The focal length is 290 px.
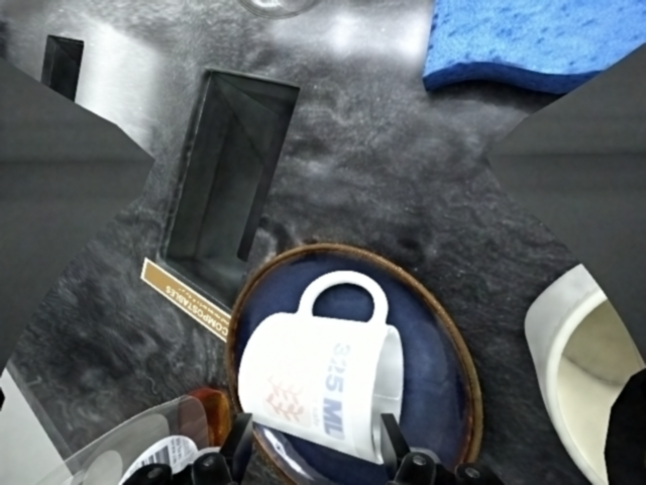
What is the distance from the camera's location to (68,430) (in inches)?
12.42

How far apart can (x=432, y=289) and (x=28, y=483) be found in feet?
1.388

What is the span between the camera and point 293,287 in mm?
271

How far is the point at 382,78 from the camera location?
24.0 cm

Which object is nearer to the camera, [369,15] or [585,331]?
[585,331]

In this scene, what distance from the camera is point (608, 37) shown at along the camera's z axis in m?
0.156

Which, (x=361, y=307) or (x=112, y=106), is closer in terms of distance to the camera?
(x=361, y=307)

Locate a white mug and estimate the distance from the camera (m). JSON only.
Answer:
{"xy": [316, 381], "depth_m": 0.170}

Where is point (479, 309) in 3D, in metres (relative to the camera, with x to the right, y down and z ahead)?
(0.114, 0.049, 0.208)

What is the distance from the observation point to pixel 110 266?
439 millimetres

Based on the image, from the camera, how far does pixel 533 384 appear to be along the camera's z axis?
194 millimetres

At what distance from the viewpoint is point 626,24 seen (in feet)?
0.502

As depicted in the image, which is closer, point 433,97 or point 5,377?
point 433,97

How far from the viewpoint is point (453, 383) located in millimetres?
201

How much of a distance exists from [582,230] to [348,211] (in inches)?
9.56

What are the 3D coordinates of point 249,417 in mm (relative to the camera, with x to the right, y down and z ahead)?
(-38, 92, 151)

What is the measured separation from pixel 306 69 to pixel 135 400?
0.449m

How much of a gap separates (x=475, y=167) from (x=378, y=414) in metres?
0.195
